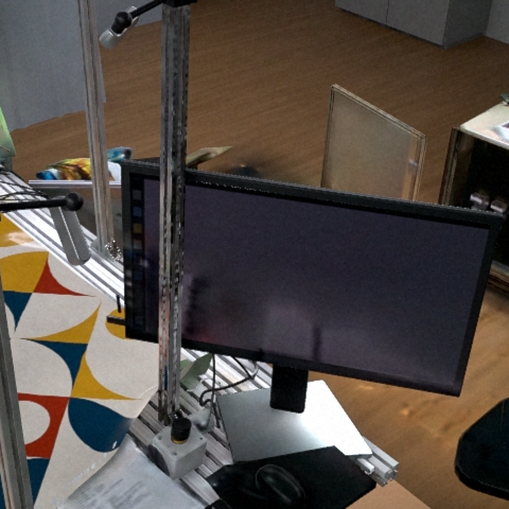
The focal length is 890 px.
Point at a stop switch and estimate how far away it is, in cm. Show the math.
Pixel: (173, 456)
Edges: (158, 467), (199, 432)
Size in the image = sqrt((199 - 158)**2 + (467 - 432)**2) = 54 px
Physical size ~ 9.6 cm
Depth = focal length * physical size / size in the image = 890 * 9.6 / 54 = 158.2 cm
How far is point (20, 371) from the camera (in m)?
1.825
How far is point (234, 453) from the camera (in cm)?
164.2
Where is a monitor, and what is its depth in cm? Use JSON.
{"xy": [288, 276], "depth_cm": 151.5}
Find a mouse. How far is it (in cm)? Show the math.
Pixel: (293, 496)
Edges: (268, 502), (293, 477)
Size in the image = sqrt((293 - 268)**2 + (502 - 477)**2) = 35 px
Physical size ~ 6.1 cm
Depth = focal length * physical size / size in the image = 890 * 6.1 / 35 = 155.1 cm
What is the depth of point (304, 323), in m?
1.560
